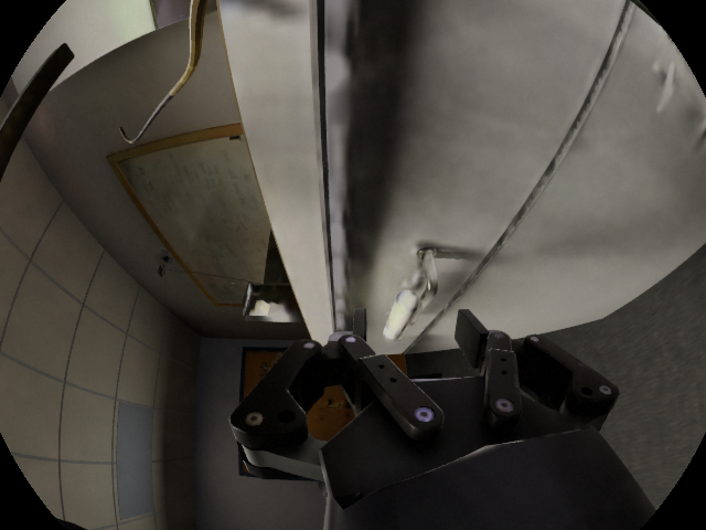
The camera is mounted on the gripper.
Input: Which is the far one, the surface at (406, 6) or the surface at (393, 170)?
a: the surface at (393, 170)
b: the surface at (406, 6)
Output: a
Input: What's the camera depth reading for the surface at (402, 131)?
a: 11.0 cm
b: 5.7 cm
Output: a
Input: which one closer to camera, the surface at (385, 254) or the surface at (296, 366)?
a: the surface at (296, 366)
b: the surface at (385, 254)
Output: a
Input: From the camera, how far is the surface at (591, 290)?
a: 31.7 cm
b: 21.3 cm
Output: a
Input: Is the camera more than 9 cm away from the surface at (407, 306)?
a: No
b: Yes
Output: b
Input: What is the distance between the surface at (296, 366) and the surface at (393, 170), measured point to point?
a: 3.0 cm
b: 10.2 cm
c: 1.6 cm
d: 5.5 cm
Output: b
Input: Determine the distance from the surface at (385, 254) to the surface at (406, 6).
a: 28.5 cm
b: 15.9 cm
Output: b
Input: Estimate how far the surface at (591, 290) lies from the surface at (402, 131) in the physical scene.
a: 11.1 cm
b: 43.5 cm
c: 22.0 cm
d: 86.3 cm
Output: b
